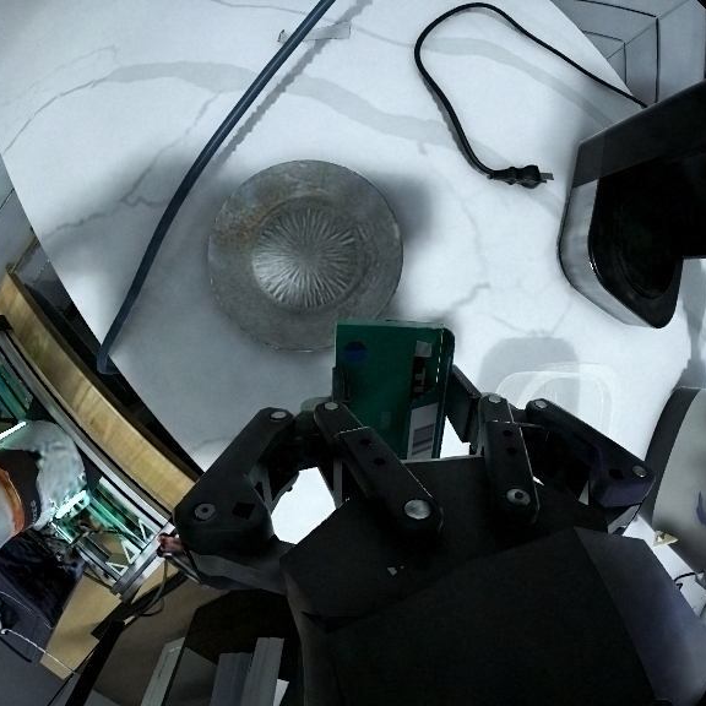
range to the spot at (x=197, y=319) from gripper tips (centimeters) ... 16.3
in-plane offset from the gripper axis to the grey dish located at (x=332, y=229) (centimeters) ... 2.8 to the left, 7.1 up
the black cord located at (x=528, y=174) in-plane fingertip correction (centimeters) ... 13.1 to the right, 12.9 up
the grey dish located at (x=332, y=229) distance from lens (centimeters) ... 24.4
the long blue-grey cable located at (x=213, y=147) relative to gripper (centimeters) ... 10.6 to the left, 13.1 up, 7.3 forward
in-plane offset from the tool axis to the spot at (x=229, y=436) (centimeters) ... 11.3 to the left, 8.4 down
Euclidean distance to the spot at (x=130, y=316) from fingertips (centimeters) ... 21.6
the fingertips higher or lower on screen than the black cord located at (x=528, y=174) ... lower
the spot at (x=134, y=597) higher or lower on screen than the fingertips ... lower
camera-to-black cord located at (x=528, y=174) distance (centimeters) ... 22.8
